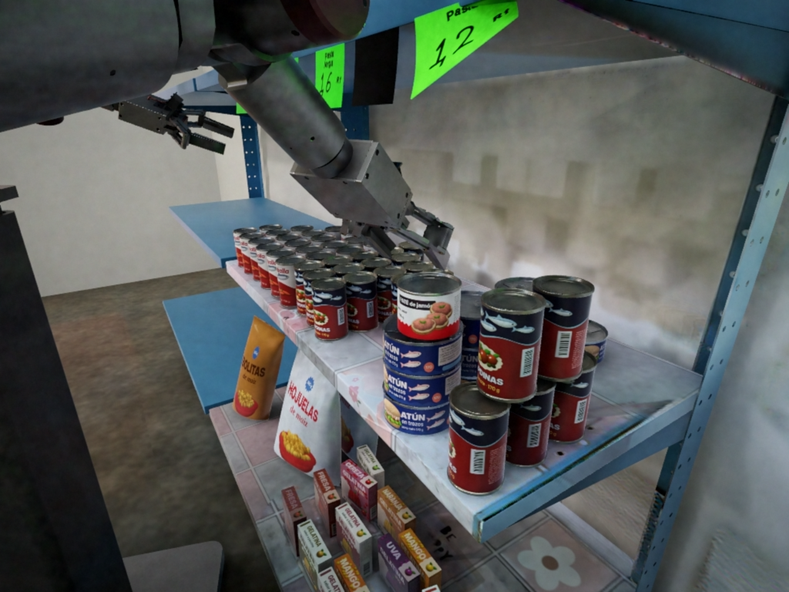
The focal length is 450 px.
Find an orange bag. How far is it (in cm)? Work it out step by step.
Location: (259, 371)
Opposite edges: (241, 364), (278, 373)
Apparent span = sqrt((278 - 241)^2 + (373 - 364)^2) = 38 px
Real span: about 8.8 cm
Distance from the camera = focal length * real span / apparent span = 450 * 8.8 / 38 = 104.2 cm
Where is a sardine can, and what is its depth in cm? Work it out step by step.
Location: (488, 417)
Opposite edges: (449, 438), (506, 439)
Apparent span = sqrt((506 - 449)^2 + (439 - 438)^2) = 57 px
Real span: about 5.1 cm
Distance from the camera = focal length * real span / apparent span = 450 * 5.1 / 57 = 40.3 cm
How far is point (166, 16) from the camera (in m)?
0.169
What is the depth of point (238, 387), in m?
1.116
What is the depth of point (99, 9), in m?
0.147
